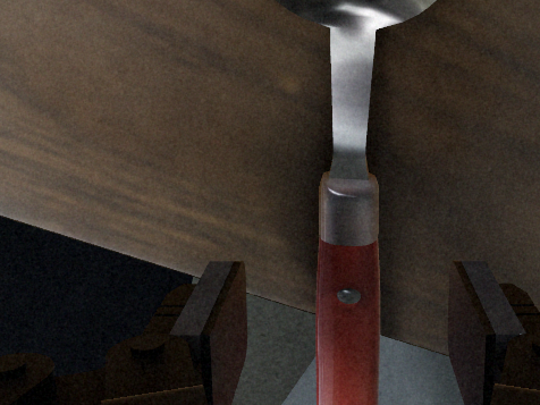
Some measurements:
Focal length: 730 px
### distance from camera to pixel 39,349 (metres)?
0.427

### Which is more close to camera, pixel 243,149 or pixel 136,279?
pixel 243,149

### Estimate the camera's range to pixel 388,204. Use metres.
0.171

